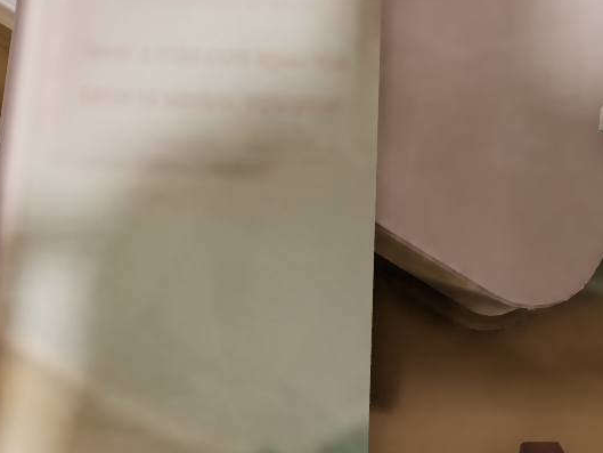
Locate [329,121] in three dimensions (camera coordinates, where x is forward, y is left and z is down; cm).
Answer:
(11.8, -0.4, -1.4)

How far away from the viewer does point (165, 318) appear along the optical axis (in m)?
0.11

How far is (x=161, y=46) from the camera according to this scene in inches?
4.70

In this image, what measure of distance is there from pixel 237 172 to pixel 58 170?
0.02 metres

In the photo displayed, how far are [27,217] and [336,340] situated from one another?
0.04 m

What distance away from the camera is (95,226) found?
0.11 meters

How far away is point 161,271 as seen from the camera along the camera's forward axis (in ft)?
0.37

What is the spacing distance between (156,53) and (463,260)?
5.1 centimetres

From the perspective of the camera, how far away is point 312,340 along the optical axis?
111 millimetres

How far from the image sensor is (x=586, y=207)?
11.8cm

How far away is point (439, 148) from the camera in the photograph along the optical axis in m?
0.12

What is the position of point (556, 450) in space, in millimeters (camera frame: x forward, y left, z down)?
(94, -28, 24)

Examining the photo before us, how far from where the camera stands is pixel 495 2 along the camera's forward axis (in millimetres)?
124

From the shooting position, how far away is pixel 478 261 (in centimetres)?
11.6

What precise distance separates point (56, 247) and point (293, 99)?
38 mm

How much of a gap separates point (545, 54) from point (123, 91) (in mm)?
59

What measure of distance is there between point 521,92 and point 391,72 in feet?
0.06

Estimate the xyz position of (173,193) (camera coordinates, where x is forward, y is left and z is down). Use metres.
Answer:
(0.115, 0.017, -0.004)
